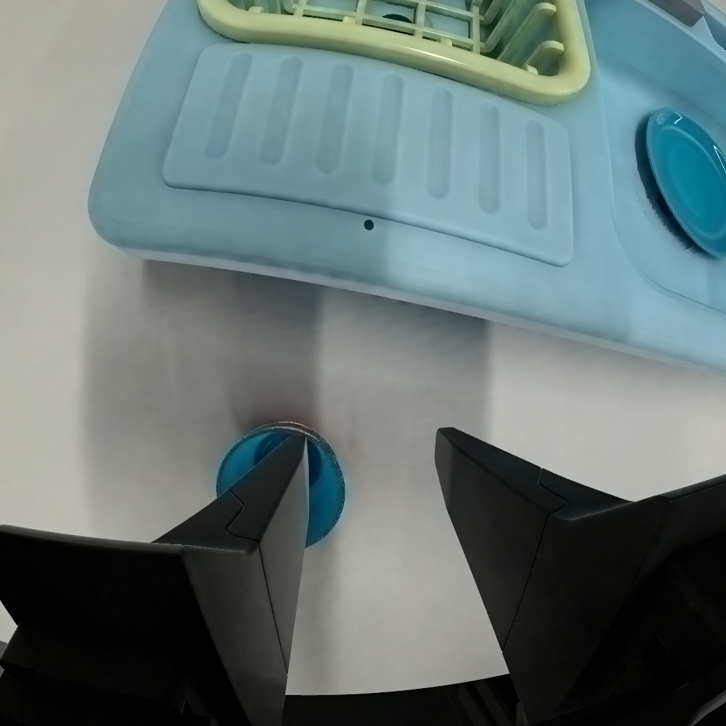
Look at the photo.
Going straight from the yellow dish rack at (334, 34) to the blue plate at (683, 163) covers 228 mm.
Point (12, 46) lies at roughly 181 mm from the camera.
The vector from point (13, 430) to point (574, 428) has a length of 314 mm.
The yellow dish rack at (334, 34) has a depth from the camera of 100 mm.
